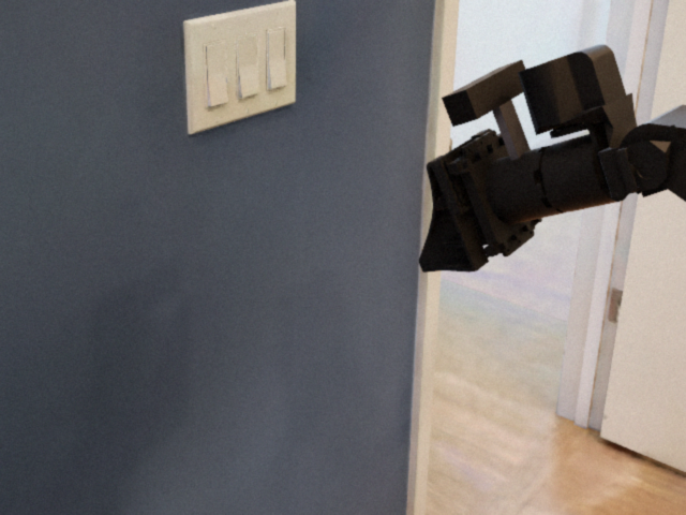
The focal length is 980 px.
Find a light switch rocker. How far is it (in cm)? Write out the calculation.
Pixel: (279, 70)
Endpoints: (277, 30), (277, 87)
Size in pixels = 87 - 30 = 57 px
True size: about 6.1 cm
Depth = focal length * true size / size in pixels = 980 * 6.1 / 57 = 104.9 cm
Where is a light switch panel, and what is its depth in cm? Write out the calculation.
Pixel: (211, 26)
Endpoints: (239, 9), (243, 117)
Size in pixels = sqrt((243 - 239)^2 + (117 - 9)^2) = 108 px
True size: about 11.4 cm
Depth = focal length * true size / size in pixels = 980 * 11.4 / 108 = 103.4 cm
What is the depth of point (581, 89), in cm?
74.1
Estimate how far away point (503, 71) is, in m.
0.81
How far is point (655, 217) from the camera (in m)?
2.09
